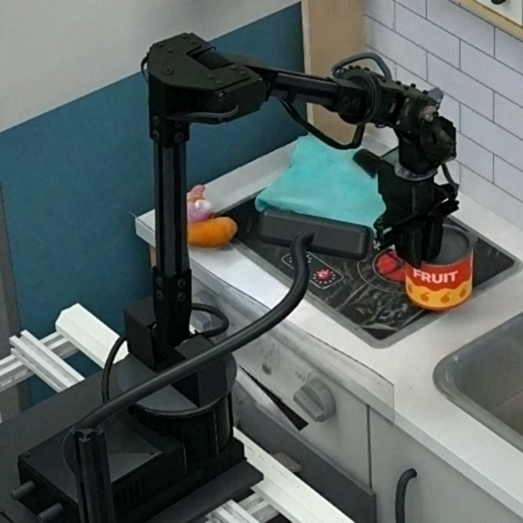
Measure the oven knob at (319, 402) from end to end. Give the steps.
True size ≈ 4.3 cm
Opposite edges: (302, 384), (333, 416)
Apparent size = √((333 - 302)² + (416 - 384)²) = 45 px
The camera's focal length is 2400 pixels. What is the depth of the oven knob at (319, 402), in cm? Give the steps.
Distance from the camera = focal length · true size / apparent size = 2400 · 4.3 / 45 = 229.3 cm
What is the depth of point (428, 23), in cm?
240.0
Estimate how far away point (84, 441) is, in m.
1.793
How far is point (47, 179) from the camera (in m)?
2.406
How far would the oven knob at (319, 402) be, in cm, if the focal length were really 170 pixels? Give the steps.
Distance from the camera = focal length · true size / apparent size = 170 · 4.3 / 45 = 16.2 cm
